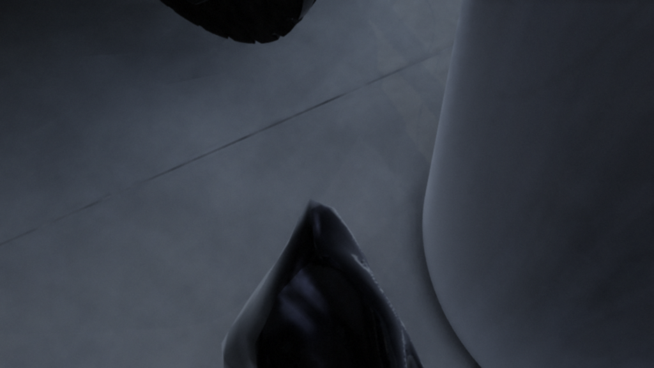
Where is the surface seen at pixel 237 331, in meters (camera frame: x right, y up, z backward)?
(-0.014, -0.023, -0.087)

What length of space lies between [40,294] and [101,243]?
0.036 meters

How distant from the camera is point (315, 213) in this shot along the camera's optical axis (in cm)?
7.5

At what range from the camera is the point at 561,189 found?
11.1 cm

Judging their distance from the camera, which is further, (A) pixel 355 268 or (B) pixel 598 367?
(B) pixel 598 367

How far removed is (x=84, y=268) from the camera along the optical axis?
0.899 feet

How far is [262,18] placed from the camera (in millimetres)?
294

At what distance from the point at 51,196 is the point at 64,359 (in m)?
0.086

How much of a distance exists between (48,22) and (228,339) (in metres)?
0.325

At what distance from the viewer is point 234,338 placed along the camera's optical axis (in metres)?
0.087

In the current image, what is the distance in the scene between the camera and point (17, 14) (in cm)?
34.9

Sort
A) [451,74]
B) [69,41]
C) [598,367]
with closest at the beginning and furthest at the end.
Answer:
[598,367]
[451,74]
[69,41]

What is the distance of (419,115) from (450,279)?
0.116 metres

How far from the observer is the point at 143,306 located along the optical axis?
26.5 cm

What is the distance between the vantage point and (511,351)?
19.4 cm

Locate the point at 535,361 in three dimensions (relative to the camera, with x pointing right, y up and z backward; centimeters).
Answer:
(6.7, -5.7, -18.1)

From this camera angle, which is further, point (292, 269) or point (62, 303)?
point (62, 303)

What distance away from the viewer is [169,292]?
10.54 inches

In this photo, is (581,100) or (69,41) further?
(69,41)

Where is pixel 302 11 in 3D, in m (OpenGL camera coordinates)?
(-0.012, 0.085, -0.277)

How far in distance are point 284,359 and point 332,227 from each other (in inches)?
0.81

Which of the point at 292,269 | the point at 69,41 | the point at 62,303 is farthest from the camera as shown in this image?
the point at 69,41

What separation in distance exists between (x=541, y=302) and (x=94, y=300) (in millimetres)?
207
